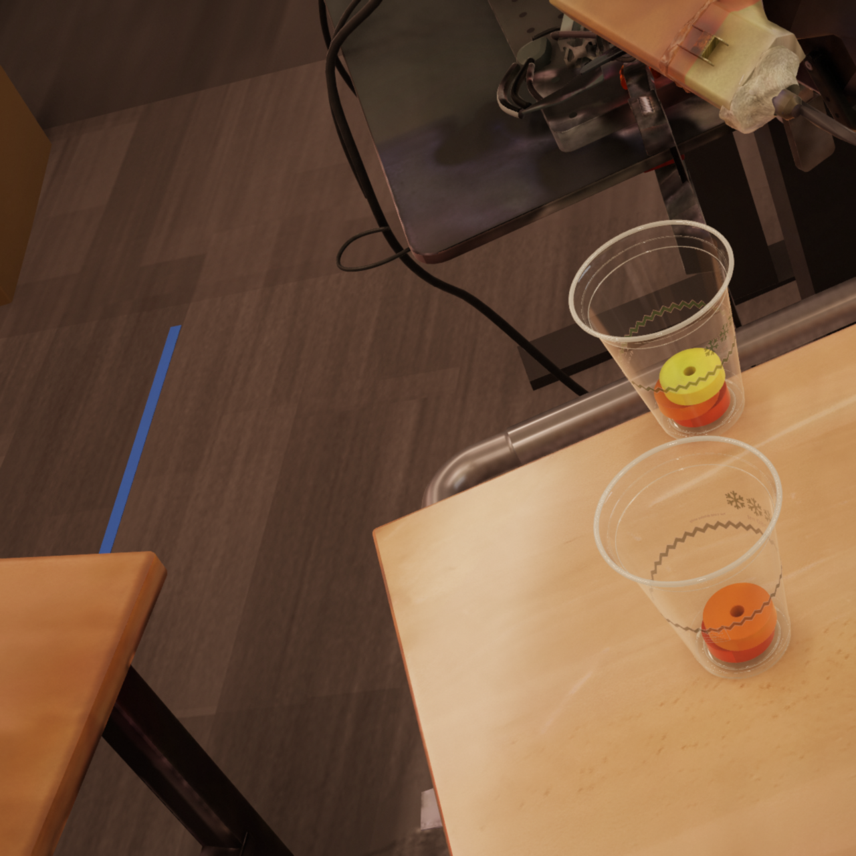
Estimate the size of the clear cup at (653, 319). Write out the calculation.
Real span ≈ 11.9 cm
Endpoints: (646, 224), (662, 428)
Apparent span = sqrt((662 - 646)^2 + (428 - 224)^2) = 205 px
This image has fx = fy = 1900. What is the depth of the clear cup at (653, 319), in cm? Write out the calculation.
Distance = focal length * real span / apparent span = 1900 * 11.9 / 205 = 110.3 cm
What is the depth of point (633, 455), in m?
1.117
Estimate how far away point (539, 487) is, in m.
1.128
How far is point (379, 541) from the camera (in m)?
1.147
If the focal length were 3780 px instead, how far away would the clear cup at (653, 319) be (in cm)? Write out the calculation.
Distance = focal length * real span / apparent span = 3780 * 11.9 / 205 = 219.4 cm
